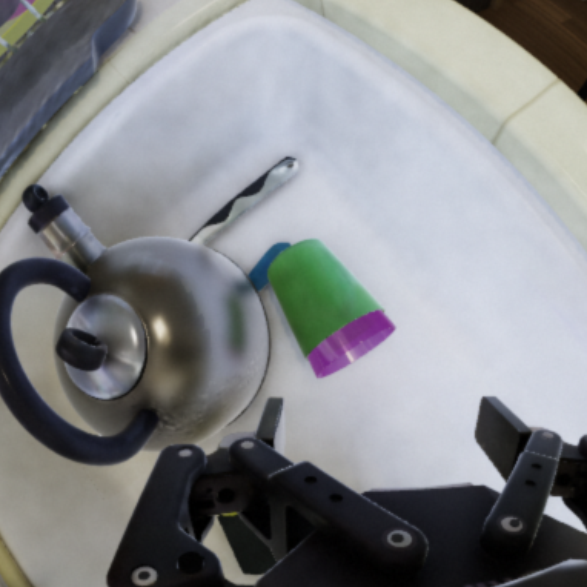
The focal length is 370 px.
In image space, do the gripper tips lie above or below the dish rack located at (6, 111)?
below

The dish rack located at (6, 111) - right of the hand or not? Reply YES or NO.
NO

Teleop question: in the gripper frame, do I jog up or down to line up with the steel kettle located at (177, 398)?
down

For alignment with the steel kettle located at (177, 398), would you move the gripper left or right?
left

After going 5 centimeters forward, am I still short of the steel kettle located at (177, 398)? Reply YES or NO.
YES

